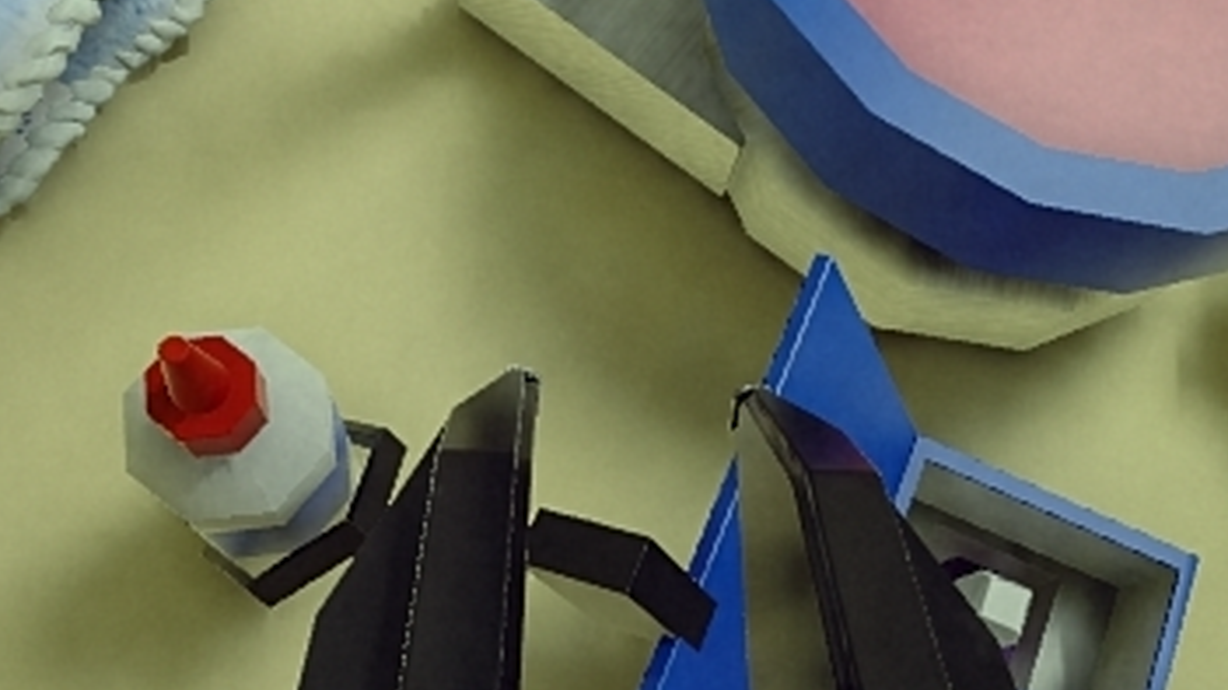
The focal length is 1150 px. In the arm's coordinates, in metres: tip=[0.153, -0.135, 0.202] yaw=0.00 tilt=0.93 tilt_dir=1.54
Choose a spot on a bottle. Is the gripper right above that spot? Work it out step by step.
Bottle: pixel (257, 401)
Spot straight below the gripper: (566, 588)
Error right in the image ~ -0.053 m
Error up in the image ~ 0.013 m
Image right, in the arm's axes = (cos(yaw), sin(yaw)) = (cos(0.00), sin(0.00)) = (1.000, 0.000)
Image up, in the arm's axes = (-sin(yaw), cos(yaw)) = (0.000, 1.000)
Move = error right * image right + error up * image up = -0.053 * (1.000, 0.000) + 0.013 * (0.000, 1.000) = (-0.053, 0.013) m
New position = tip + move = (0.153, -0.135) + (-0.053, 0.013) = (0.100, -0.122) m
Distance to move = sqrt((-0.053)**2 + 0.013**2) = 0.055 m
Lined up (within 0.02 m)? 0.055 >= 0.02, so no
